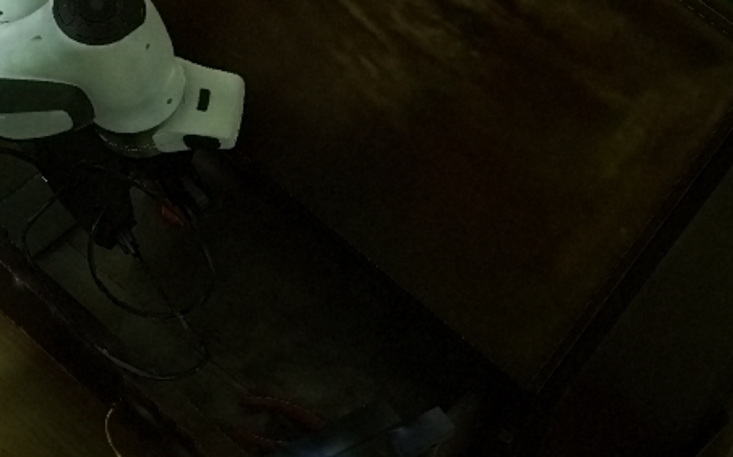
For this image, determine the depth of pixel [75, 271]. I need it in m. A rough figure will do. Answer: Around 1.7 metres.
For this image, determine the depth of pixel [699, 213]. I need it in m. A rough figure will do. Answer: Around 1.5 metres.
For this image, determine the depth of pixel [634, 46]. I need it in m. A rough figure will do. Answer: Around 1.5 metres.
For this image, determine the depth of pixel [446, 344]. I need it in m. A rough figure will do. Answer: Around 1.7 metres.
